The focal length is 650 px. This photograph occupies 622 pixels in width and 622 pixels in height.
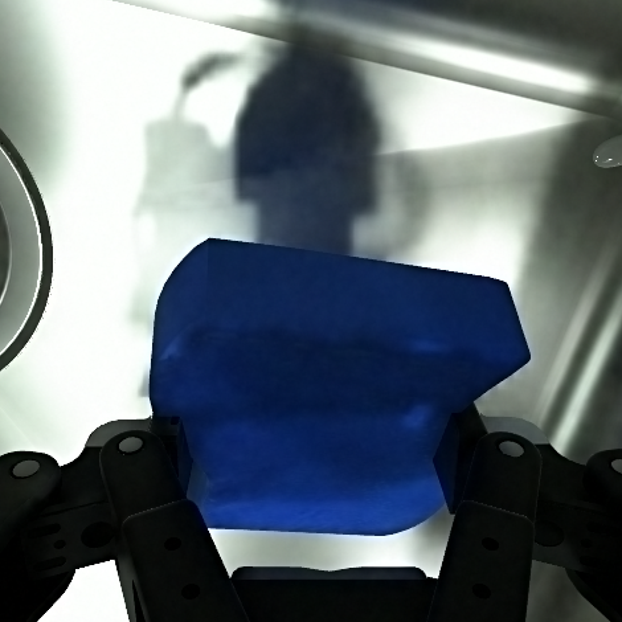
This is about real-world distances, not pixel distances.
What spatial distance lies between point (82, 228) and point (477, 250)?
126 mm

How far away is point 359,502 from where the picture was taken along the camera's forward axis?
0.181 meters

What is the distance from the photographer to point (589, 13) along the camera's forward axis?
171 mm

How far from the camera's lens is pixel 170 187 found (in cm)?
19.5

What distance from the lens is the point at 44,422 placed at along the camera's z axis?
0.226 m

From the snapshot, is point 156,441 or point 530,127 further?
point 530,127

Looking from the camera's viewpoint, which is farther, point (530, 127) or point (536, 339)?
point (536, 339)

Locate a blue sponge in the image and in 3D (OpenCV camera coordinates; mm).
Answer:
[326,339], at (3, 5, 115)

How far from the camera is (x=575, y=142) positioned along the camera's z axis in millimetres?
198

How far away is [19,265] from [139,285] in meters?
0.039

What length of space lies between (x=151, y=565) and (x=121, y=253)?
0.128m

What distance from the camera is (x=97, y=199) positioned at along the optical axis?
0.195m

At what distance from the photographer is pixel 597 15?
6.74 inches

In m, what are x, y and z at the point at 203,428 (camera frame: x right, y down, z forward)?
(-0.024, 0.025, 0.142)

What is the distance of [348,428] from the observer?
14.4 centimetres

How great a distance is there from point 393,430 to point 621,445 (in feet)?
0.401

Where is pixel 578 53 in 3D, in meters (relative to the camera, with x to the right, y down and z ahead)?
(0.076, -0.073, 0.182)
